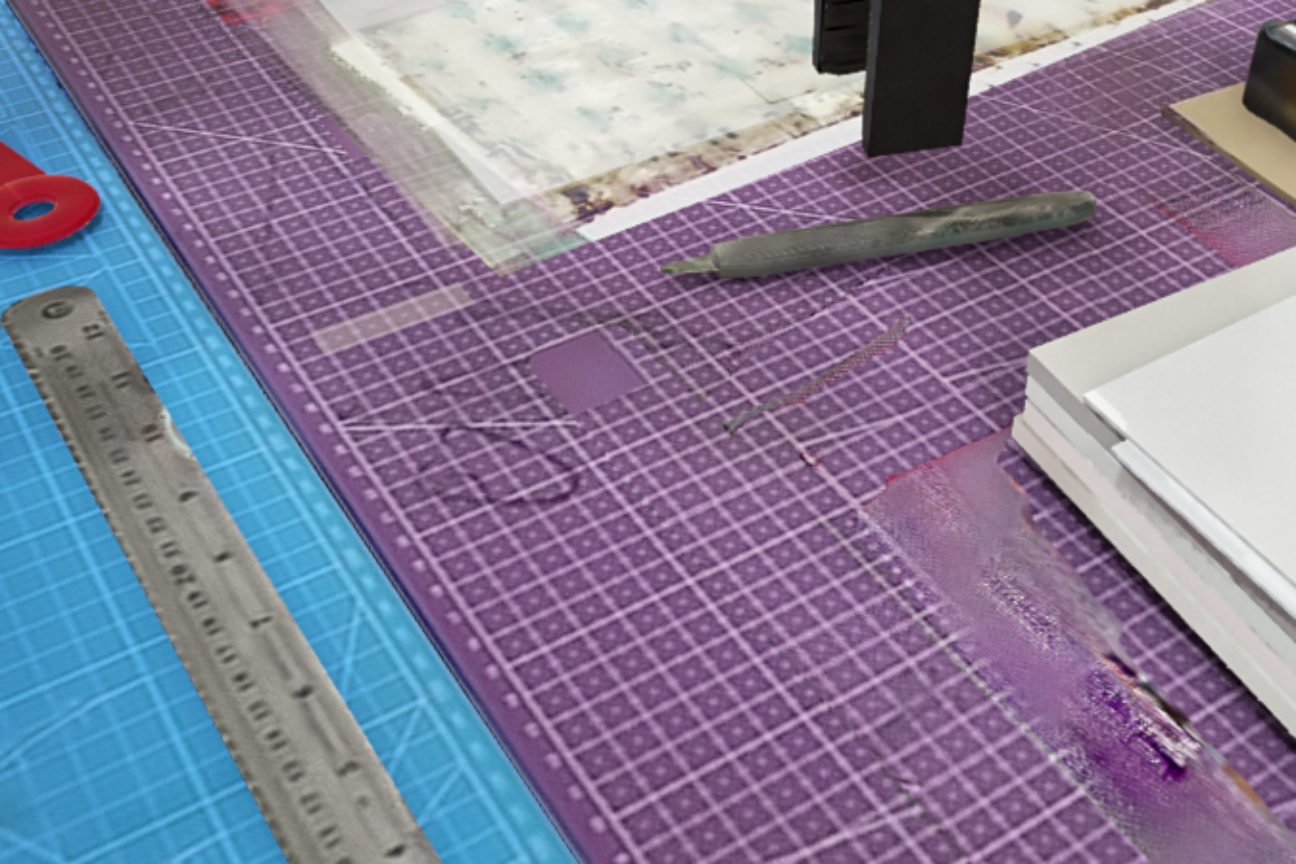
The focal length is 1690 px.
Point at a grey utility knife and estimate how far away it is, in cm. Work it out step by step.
Position in the image: (993, 221)
Opposite edges: (660, 270), (1095, 204)
Size in the image = sqrt((1095 - 660)^2 + (270 - 204)^2) = 440 px
True size: about 14.2 cm
Distance = focal length * true size / size in the image = 1690 * 14.2 / 440 = 54.5 cm
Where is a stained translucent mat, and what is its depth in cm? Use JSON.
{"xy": [594, 66], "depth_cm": 60.6}
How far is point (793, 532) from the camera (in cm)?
43.3
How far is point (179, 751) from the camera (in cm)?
37.3
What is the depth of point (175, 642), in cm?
39.5
